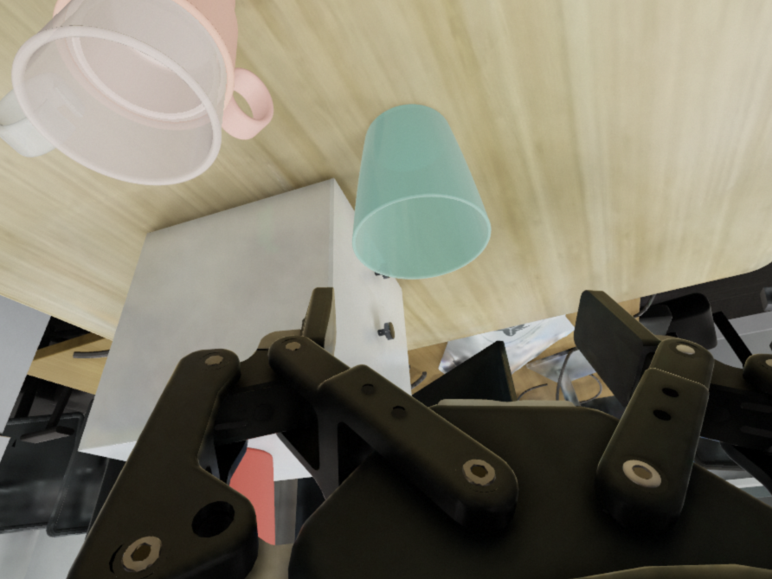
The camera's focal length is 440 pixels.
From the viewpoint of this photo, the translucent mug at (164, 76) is 8 inches away.
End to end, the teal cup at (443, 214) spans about 4 inches.
